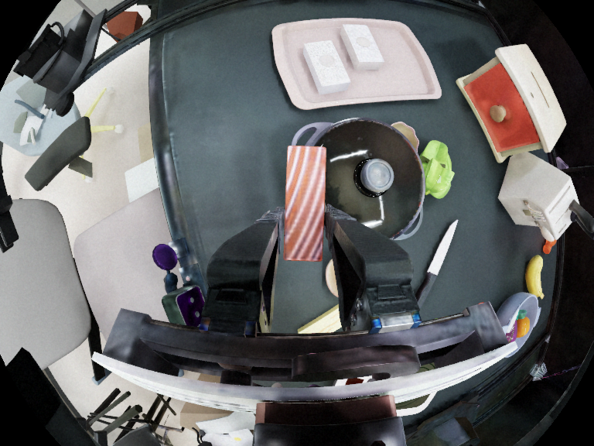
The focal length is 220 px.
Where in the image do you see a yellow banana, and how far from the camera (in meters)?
(534,265), 0.238 meters

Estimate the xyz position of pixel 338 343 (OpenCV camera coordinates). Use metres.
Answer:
(0.013, 0.036, 0.060)

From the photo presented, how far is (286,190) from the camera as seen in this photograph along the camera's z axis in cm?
14.2

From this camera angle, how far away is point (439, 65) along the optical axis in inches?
9.50

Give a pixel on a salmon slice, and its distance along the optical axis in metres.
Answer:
[305, 187], 0.142 metres

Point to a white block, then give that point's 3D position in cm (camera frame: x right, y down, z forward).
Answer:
(354,39), at (7.4, -23.5, 21.3)

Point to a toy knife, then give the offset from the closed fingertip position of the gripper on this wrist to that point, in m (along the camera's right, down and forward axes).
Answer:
(423, 292), offset (0.156, 0.096, 0.094)

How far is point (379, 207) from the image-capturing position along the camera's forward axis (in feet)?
0.58

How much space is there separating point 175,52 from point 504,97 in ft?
1.55

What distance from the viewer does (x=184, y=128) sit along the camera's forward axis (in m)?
0.24

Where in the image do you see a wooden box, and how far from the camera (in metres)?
(498, 104), 0.190 metres

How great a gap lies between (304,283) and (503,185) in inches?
13.57

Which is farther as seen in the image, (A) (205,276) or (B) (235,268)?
(A) (205,276)

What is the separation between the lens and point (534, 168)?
0.616 ft

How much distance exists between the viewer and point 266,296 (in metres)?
0.11

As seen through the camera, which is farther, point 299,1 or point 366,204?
point 299,1

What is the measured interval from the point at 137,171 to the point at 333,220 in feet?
2.13

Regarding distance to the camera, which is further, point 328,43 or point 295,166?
point 328,43

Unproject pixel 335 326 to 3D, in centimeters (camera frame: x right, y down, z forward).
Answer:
(4.6, 12.4, 24.6)

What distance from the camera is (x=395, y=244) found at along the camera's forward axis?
8.5 cm

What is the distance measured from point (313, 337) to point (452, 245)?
28.3cm

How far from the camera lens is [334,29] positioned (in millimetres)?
232
